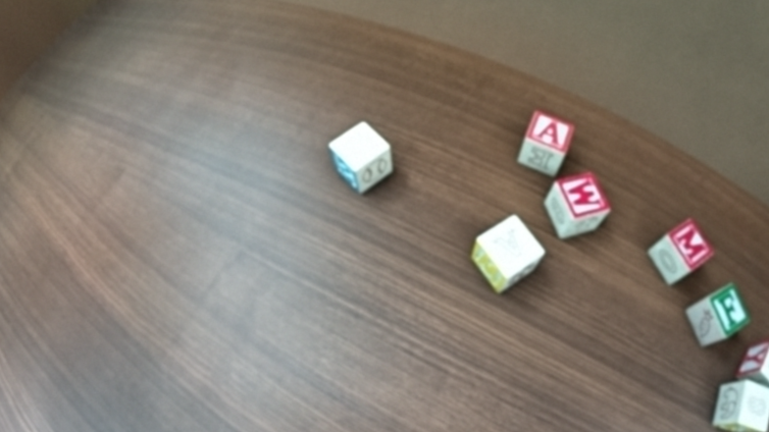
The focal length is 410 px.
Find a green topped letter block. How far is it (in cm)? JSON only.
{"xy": [718, 313], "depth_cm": 22.1}
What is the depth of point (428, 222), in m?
0.284
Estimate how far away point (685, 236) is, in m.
0.243
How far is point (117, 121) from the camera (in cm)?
34.0
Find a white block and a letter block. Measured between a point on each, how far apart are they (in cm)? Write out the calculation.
White block: at (360, 163), depth: about 26.6 cm
Letter block: at (760, 364), depth: about 20.8 cm
Offset across the image: about 30.7 cm
Depth offset = 26.6 - 20.8 = 5.8 cm
Total distance = sqrt(offset across the image^2 + depth offset^2) = sqrt(30.7^2 + 5.8^2) = 31.2 cm
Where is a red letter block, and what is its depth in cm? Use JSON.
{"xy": [573, 202], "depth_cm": 25.4}
